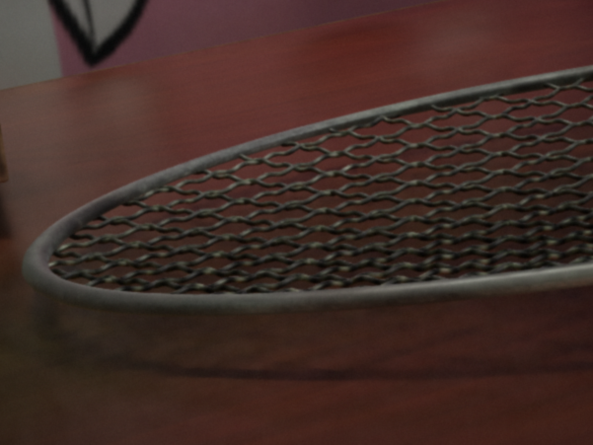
Input: Which one is deeper in the image, the point at x=284, y=290 or the point at x=158, y=226?
[A] the point at x=284, y=290
[B] the point at x=158, y=226
Output: B
Input: camera distance: the point at x=133, y=216 less than the point at x=53, y=360?
[A] No
[B] Yes
Output: A
Input: Is the distance from the camera to the point at x=206, y=374 smaller than the distance from the camera to the point at x=473, y=120?
[A] Yes
[B] No
Output: A
